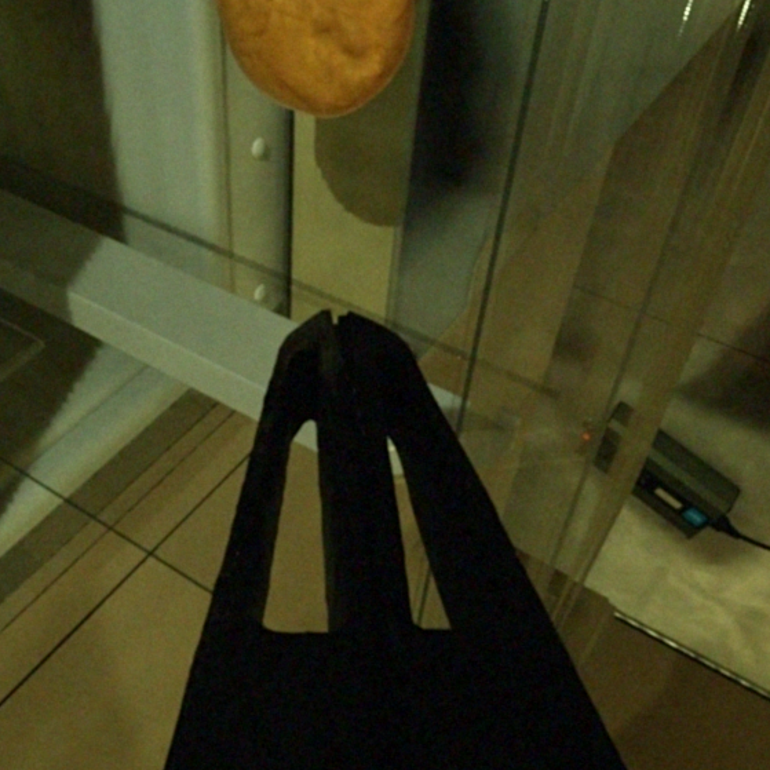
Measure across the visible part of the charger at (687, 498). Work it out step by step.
True span ≈ 10.4 cm
Endpoints: (669, 523), (711, 467)
Apparent span = √((711 - 669)² + (523 - 467)²) = 70 px
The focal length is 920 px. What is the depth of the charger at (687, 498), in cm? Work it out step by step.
Distance = focal length · true span / apparent span = 920 · 10.4 / 70 = 136.7 cm
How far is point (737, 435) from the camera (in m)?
1.275
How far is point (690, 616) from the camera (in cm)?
152.4
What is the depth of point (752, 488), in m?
1.309
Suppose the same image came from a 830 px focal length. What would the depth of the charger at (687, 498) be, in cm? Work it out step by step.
Distance = focal length · true span / apparent span = 830 · 10.4 / 70 = 123.3 cm
